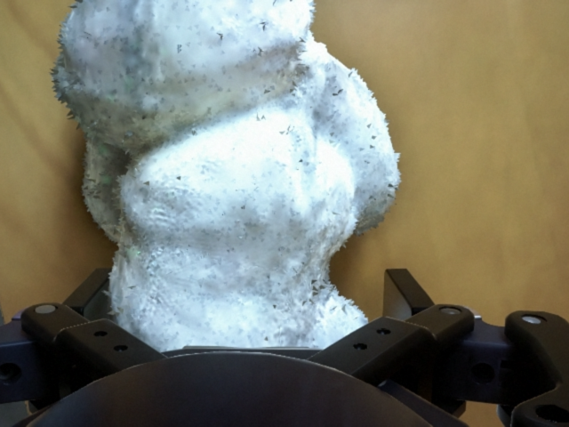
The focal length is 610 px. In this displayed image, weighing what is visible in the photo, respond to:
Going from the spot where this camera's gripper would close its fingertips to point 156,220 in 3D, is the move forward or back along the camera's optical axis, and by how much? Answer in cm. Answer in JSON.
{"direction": "back", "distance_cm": 5.2}

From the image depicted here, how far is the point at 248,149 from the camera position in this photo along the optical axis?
0.159 meters

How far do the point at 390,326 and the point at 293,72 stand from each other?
0.251 feet

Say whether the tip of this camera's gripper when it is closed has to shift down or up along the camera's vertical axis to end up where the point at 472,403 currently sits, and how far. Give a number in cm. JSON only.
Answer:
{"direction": "down", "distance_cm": 4.8}

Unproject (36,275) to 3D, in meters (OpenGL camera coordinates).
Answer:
(-0.090, -0.022, -0.218)

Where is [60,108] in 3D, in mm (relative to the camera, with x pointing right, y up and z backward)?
(-80, 38, -216)

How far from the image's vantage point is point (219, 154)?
15.7cm

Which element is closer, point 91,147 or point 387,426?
point 387,426

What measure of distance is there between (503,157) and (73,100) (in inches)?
6.07

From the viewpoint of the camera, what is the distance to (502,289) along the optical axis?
0.760 ft

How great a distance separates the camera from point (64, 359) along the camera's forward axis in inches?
5.03

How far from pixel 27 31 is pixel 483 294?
192mm

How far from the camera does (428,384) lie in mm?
133

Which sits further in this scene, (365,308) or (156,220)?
(365,308)

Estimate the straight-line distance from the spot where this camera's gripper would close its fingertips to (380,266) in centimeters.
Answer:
5.0

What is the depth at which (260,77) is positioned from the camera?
0.161 metres

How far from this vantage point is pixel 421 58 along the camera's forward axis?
22.5cm

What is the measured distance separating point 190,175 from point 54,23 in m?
0.100

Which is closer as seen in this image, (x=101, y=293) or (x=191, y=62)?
(x=191, y=62)

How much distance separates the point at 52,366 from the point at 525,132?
18.2 centimetres

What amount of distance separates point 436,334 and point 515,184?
0.375 feet

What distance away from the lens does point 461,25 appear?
0.226 metres

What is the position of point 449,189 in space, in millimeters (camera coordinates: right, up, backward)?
(61, 9, -228)

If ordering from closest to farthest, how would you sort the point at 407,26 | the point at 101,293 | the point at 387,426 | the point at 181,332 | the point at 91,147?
1. the point at 387,426
2. the point at 181,332
3. the point at 101,293
4. the point at 91,147
5. the point at 407,26

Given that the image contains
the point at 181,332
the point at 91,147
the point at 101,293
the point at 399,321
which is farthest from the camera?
the point at 91,147

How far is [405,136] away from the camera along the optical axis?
0.226m

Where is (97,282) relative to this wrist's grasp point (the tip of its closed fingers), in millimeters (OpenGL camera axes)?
(-44, 4, 33)
